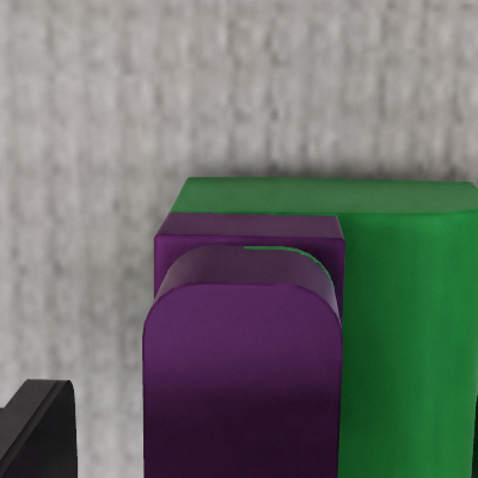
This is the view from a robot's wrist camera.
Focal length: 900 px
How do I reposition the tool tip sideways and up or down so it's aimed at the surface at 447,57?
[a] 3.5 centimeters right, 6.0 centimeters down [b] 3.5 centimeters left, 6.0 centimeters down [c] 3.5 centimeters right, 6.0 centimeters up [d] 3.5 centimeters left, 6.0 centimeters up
[c] 3.5 centimeters right, 6.0 centimeters up
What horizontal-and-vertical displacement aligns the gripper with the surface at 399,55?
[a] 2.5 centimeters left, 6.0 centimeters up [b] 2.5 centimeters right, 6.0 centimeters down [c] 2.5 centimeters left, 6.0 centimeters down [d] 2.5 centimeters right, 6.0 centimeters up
[d] 2.5 centimeters right, 6.0 centimeters up
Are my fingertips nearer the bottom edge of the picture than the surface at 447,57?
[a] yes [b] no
[a] yes
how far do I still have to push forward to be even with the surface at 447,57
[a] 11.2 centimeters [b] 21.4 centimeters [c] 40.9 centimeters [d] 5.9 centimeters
[d] 5.9 centimeters
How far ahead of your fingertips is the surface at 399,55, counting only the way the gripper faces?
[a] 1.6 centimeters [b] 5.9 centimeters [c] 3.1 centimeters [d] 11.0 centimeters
[b] 5.9 centimeters
